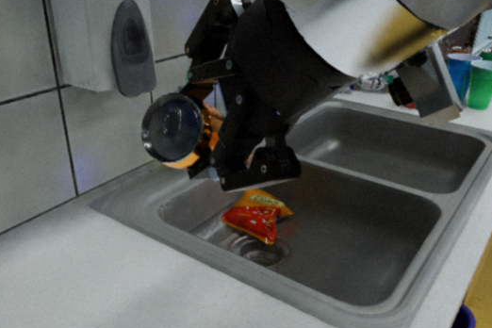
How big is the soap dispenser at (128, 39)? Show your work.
Actual span: about 13.8 cm
Edges: (122, 1), (138, 96)
Span in the image = sqrt((138 - 122)^2 + (96 - 1)^2) = 96 px
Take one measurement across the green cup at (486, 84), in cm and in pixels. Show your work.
Actual span: about 13.8 cm
Edges: (484, 110), (489, 61)
Span in the image = sqrt((489 - 484)^2 + (110 - 61)^2) = 49 px
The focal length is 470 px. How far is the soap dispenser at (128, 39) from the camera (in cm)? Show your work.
Distance from the camera = focal length * actual span / span in the image = 470 * 13.8 / 96 = 67.6 cm
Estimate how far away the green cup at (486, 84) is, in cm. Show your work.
Distance from the camera = focal length * actual span / span in the image = 470 * 13.8 / 49 = 132.4 cm
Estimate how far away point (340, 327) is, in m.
0.576
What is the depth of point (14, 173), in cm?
72.9
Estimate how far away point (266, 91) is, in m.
0.271
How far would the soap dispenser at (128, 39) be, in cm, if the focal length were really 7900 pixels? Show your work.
Distance from the camera = focal length * actual span / span in the image = 7900 * 13.8 / 96 = 1135.6 cm
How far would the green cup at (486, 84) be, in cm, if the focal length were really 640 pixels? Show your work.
Distance from the camera = focal length * actual span / span in the image = 640 * 13.8 / 49 = 180.2 cm
